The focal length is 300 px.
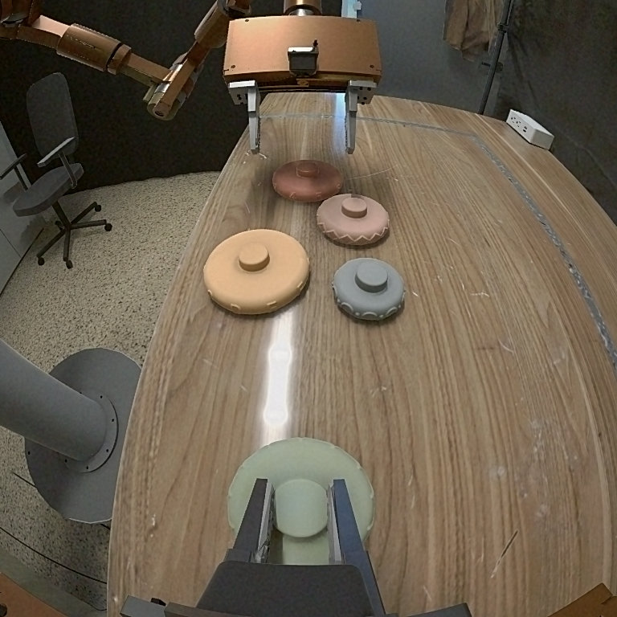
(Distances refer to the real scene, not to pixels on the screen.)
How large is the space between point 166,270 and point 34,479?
1.161m

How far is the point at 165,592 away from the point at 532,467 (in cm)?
27.3

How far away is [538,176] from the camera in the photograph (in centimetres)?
42.6

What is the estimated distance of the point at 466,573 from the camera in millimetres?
125

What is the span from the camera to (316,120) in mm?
499

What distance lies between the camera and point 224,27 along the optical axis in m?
0.310

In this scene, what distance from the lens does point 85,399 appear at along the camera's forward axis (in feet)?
2.007

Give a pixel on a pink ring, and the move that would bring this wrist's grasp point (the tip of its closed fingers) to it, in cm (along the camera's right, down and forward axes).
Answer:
(353, 221), offset (4.8, -16.1, 17.9)

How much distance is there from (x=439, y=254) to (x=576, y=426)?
0.216 metres

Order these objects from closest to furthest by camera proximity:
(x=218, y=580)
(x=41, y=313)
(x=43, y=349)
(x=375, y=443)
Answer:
(x=218, y=580)
(x=375, y=443)
(x=43, y=349)
(x=41, y=313)

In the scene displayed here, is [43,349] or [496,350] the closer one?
[496,350]

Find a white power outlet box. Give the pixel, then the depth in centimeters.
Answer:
(532,137), 51.8 centimeters

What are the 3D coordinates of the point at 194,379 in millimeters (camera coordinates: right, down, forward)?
(-84, 53, 210)

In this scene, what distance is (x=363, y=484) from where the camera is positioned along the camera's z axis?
11.5cm

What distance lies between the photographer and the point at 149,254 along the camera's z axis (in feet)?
5.003

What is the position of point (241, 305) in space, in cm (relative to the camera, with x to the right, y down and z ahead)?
(-5.2, -0.2, 23.1)

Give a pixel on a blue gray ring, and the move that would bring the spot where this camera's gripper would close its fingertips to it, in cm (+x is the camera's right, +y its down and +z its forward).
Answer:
(369, 280), offset (5.0, -9.7, 12.2)

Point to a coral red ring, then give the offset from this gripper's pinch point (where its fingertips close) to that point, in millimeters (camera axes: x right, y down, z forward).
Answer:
[316,186], offset (13, -213, 215)

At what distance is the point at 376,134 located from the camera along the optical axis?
1.514 feet

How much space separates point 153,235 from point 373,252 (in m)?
1.706

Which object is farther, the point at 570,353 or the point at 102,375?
the point at 102,375
